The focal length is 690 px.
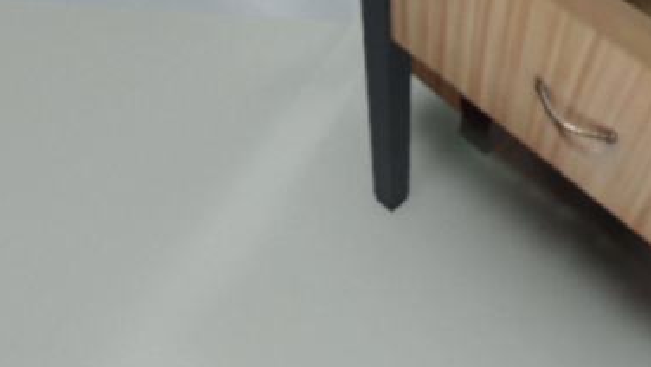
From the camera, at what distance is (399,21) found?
0.603 metres

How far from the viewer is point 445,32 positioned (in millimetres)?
552

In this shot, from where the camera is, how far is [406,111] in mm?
955

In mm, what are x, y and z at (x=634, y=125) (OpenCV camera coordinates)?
(201, -38, 432)

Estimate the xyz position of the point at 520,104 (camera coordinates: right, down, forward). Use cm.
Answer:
(15.2, -6.1, 52.4)

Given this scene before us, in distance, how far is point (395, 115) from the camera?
3.085 ft

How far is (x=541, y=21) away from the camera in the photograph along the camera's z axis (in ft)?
1.477

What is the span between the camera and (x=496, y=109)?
0.557 meters

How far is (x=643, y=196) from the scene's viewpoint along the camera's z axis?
0.465 meters

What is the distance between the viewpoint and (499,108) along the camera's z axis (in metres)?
0.551

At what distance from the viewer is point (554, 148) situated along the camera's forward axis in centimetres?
51.9

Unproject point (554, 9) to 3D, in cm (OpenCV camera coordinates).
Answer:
(14.7, -11.1, 43.3)
